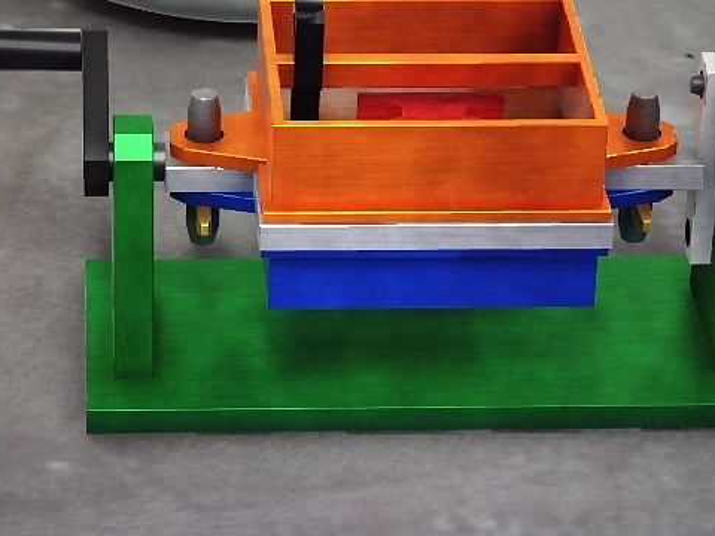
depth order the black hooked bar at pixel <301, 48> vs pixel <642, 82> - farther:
pixel <642, 82>
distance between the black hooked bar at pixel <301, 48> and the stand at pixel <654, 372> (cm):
18
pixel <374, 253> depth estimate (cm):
120
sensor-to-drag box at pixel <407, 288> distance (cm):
121
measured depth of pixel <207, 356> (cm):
126
